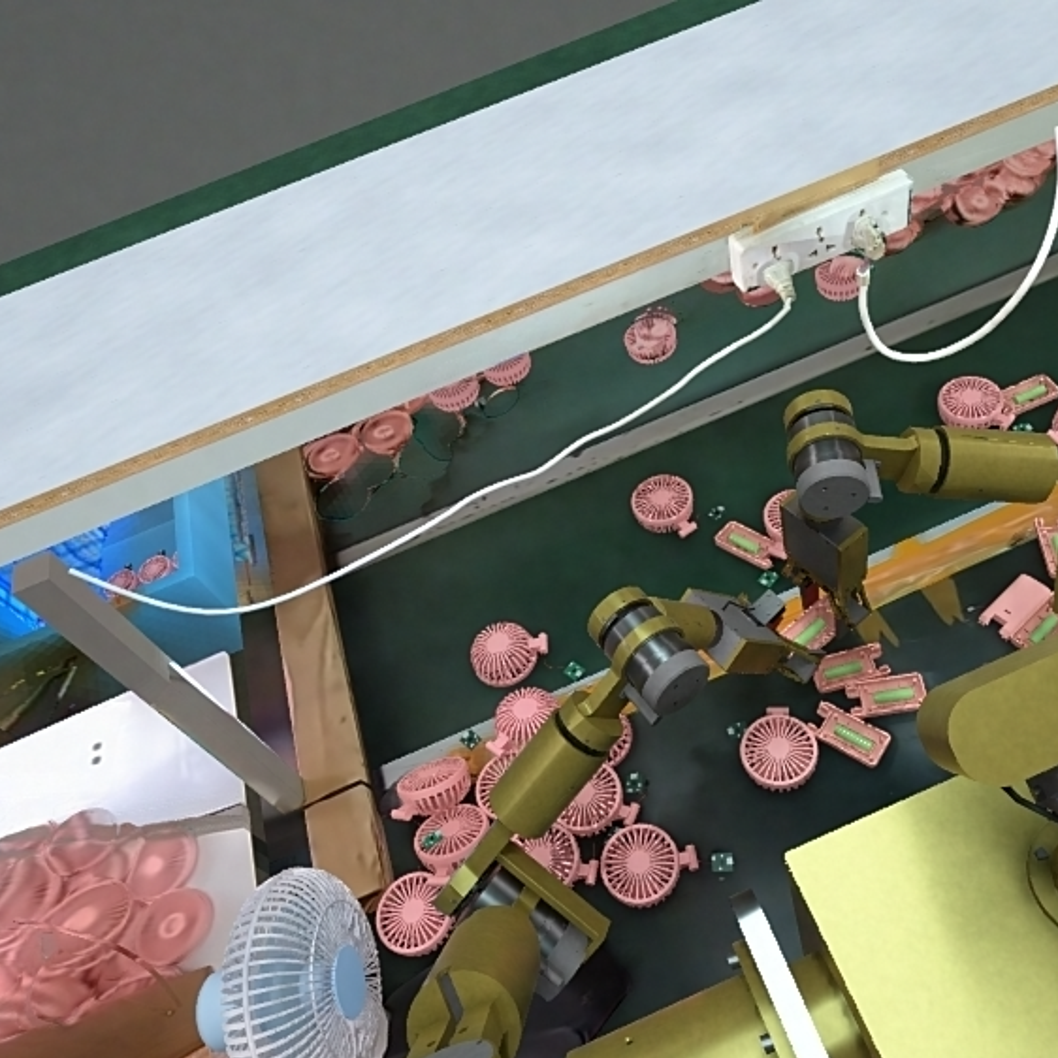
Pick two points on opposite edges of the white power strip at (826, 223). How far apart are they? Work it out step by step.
Real span ~ 17.7 cm
Edges: (730, 262), (912, 190)
Span in pixels = sqrt((912 - 730)**2 + (262 - 190)**2) = 196 px
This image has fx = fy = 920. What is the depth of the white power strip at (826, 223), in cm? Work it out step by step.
Depth = focal length * real span / span in pixels = 920 * 17.7 / 196 = 83.1 cm
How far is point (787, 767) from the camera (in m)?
1.109
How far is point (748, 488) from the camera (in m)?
1.427
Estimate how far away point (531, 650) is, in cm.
129.7
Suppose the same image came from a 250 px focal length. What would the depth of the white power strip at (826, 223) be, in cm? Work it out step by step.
Depth = focal length * real span / span in pixels = 250 * 17.7 / 196 = 22.6 cm
